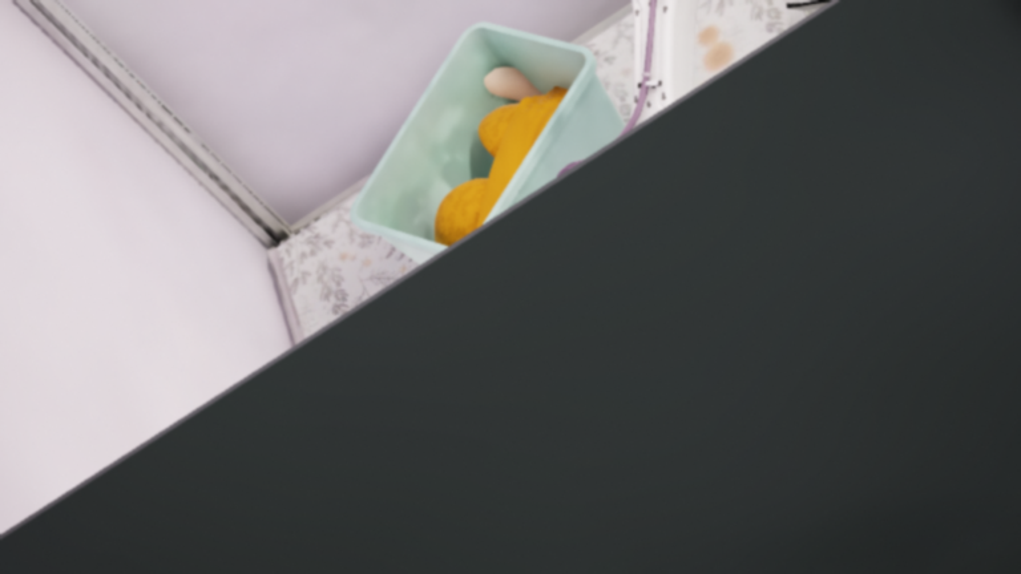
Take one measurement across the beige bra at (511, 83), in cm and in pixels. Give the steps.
Actual span ≈ 6.5 cm
Endpoints: (485, 76), (538, 90)
Apparent span = √((538 − 485)² + (90 − 76)²) = 55 px
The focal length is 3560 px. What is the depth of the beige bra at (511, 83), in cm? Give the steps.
Distance = focal length × actual span / apparent span = 3560 × 6.5 / 55 = 420.7 cm
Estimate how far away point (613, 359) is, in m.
2.87
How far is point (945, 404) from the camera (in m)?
3.01
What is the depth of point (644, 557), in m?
3.05
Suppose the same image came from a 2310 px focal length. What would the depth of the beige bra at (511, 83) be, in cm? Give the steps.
Distance = focal length × actual span / apparent span = 2310 × 6.5 / 55 = 273.0 cm
